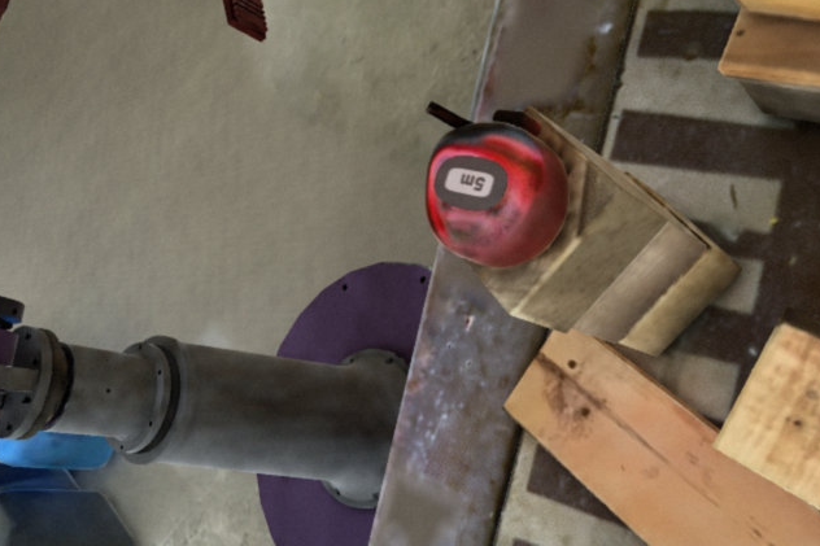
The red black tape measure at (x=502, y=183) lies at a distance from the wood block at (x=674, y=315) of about 21 cm.
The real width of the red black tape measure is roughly 8 cm.
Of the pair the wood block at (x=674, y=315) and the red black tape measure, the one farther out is the wood block.
